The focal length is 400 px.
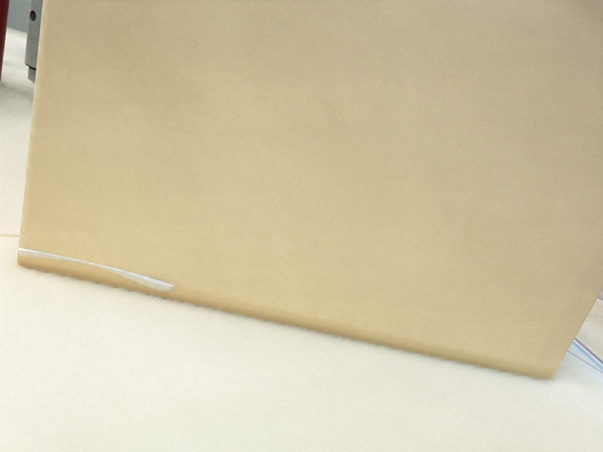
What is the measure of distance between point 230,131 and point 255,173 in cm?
2.8

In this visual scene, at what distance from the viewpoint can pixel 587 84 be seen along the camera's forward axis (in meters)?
0.246

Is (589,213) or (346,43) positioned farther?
(589,213)

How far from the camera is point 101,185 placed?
0.228 meters

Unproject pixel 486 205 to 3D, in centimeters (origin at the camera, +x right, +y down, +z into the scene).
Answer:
(12.0, -1.3, 26.1)

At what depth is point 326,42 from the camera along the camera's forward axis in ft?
0.715

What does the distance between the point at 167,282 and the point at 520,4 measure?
0.862ft

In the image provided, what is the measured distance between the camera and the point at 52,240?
23.5 cm

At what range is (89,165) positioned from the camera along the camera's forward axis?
0.224 metres

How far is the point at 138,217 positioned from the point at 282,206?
3.36 inches

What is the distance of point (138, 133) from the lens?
0.726 feet

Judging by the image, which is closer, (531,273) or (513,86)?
(513,86)

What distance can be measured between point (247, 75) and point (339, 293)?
0.146 meters

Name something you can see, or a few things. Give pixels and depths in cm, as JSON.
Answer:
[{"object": "thin grey strip", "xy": [134, 277], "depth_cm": 24.7}]

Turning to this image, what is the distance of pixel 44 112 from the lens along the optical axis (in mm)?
213

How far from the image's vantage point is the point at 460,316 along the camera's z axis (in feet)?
0.931

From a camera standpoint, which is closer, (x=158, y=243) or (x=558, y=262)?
(x=158, y=243)

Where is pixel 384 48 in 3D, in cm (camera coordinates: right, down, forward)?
(4.6, -9.9, 22.3)
